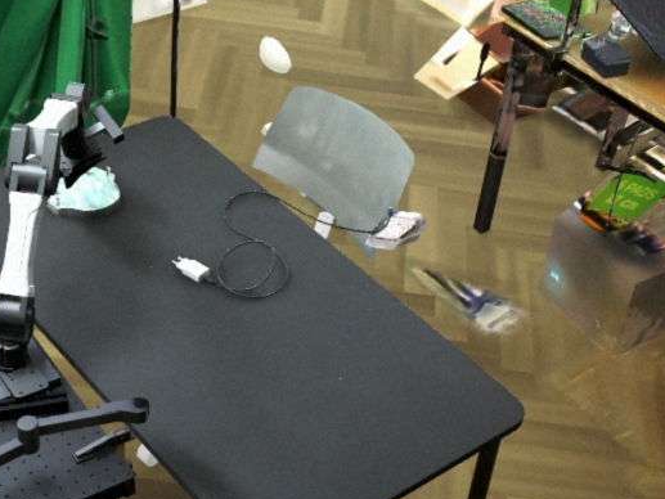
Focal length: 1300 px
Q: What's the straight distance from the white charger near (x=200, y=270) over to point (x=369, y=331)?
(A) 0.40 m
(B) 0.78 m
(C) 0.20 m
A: A
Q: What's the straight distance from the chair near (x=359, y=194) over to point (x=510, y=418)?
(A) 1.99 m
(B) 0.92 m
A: B
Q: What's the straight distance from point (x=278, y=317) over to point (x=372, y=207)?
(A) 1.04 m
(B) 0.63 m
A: B
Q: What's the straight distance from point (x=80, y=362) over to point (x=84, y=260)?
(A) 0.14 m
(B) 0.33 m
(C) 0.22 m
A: B
